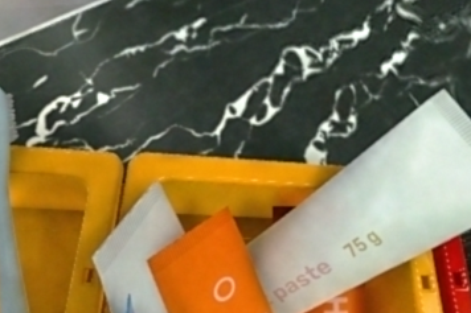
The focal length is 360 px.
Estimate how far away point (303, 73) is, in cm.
26.1
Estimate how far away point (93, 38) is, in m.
0.25
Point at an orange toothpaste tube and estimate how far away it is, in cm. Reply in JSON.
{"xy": [201, 274], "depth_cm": 12.3}
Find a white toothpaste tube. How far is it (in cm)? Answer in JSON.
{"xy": [379, 197], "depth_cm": 12.4}
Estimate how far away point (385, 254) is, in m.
0.13
